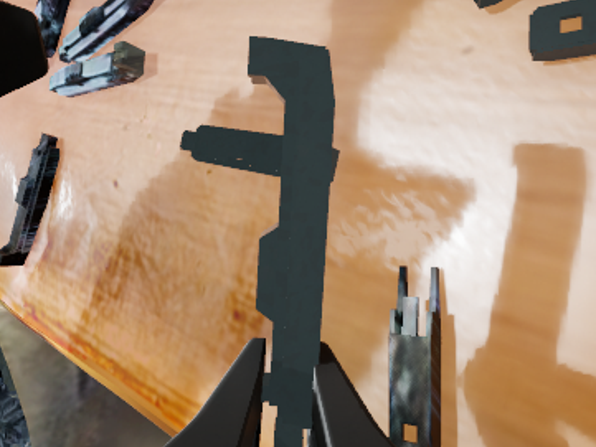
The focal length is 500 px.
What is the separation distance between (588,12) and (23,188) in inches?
10.70

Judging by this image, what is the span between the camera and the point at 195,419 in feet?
0.229

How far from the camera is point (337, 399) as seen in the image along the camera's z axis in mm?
78

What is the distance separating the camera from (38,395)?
1.072 ft

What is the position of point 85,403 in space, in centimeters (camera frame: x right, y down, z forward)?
(-14.9, 12.5, 35.1)

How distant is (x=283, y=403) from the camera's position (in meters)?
0.092

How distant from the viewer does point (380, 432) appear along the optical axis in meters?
0.069

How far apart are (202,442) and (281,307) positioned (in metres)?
0.031

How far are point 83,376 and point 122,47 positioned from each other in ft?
0.775

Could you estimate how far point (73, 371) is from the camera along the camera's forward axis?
0.346 meters

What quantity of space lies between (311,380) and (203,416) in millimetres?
26

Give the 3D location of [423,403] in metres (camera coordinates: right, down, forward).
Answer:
(0.035, 0.051, 0.142)

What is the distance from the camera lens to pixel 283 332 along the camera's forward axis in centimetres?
9.2

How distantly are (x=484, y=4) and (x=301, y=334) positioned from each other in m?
0.115

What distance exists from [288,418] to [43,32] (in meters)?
0.281

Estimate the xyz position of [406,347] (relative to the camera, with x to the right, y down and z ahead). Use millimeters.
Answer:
(32, 36, 146)

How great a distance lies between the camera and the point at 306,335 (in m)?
0.090

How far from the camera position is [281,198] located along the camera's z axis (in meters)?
0.089
